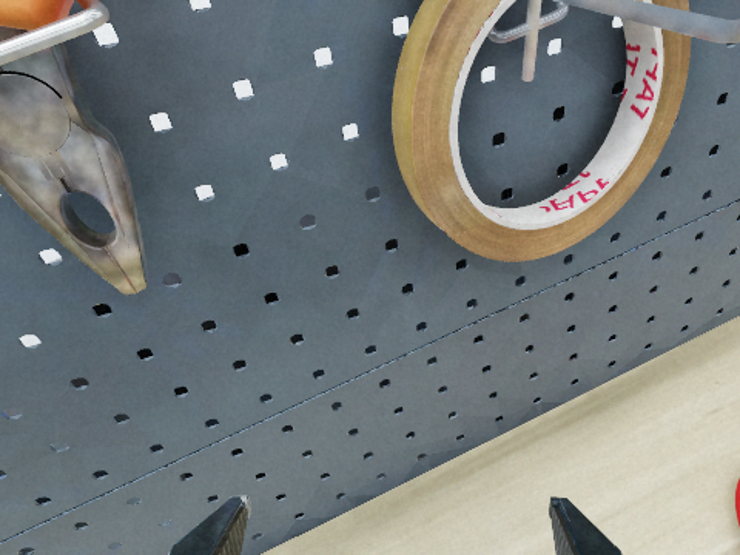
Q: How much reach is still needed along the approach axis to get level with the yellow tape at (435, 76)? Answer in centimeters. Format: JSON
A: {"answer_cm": 7.5}
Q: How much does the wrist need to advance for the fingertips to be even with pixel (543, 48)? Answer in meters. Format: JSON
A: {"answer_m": 0.116}
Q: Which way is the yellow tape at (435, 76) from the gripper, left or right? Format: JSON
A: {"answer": "right"}
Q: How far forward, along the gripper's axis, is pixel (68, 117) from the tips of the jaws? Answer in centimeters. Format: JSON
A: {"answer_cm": 3.5}
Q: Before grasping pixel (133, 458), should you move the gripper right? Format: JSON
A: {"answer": false}
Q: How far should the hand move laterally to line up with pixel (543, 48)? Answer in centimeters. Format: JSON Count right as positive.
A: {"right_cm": 4.7}
